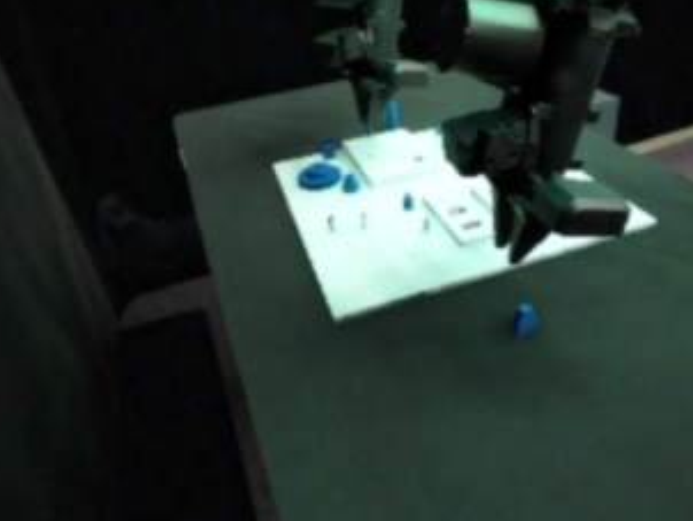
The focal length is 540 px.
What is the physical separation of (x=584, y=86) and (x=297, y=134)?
2.086 feet

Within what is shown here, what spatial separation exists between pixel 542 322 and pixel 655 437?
13.7 cm

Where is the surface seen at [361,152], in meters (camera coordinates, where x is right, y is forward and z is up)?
(0.026, 0.804, 0.164)

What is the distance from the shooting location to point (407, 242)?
620 mm

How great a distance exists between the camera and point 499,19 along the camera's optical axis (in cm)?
34.0

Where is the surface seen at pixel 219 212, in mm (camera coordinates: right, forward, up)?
(-167, 751, 68)

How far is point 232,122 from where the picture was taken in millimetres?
1033

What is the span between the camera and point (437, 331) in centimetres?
50.7

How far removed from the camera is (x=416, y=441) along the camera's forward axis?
418 millimetres

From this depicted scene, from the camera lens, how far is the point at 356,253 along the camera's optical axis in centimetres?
61.6

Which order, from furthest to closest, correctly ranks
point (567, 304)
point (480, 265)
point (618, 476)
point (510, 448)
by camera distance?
1. point (480, 265)
2. point (567, 304)
3. point (510, 448)
4. point (618, 476)

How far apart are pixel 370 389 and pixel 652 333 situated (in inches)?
9.98

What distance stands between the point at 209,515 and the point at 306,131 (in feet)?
2.77

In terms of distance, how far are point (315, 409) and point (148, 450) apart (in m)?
1.09

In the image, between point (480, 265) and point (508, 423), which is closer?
point (508, 423)

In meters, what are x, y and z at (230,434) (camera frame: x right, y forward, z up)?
(-0.273, 1.416, -0.419)

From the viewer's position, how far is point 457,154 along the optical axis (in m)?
0.40

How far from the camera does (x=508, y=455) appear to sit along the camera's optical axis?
39.6 cm

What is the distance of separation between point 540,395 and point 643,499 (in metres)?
0.10

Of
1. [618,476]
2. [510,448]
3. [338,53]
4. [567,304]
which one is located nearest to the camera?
[618,476]

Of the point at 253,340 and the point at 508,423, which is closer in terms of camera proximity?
the point at 508,423

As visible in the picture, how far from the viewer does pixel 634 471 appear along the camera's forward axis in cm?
36.9
